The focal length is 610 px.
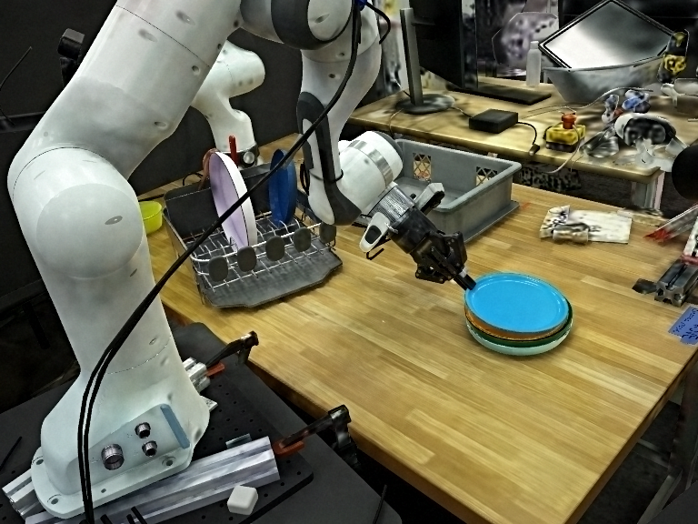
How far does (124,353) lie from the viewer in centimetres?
68.5

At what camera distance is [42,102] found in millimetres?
1714

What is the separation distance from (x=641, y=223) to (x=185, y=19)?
44.73 inches

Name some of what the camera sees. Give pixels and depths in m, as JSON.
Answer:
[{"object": "light turquoise plate", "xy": [490, 345], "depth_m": 1.038}, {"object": "bright blue plate", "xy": [515, 293], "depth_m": 1.100}]

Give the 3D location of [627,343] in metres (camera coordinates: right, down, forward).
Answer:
(0.470, 0.137, 1.025)

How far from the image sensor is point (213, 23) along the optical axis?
0.609 metres

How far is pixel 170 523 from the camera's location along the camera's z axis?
0.747m

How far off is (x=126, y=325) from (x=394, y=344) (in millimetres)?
566

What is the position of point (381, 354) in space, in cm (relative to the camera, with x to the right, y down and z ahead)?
(5.7, 16.4, 107.8)

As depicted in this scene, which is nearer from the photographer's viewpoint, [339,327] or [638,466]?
[339,327]

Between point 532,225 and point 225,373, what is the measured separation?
802mm

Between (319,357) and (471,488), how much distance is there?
374 millimetres

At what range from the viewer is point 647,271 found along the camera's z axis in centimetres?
120.0

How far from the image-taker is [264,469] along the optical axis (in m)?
0.766

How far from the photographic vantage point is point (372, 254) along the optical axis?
1391mm

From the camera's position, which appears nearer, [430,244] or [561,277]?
[430,244]

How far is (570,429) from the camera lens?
879 millimetres

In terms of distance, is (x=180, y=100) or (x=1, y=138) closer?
(x=180, y=100)
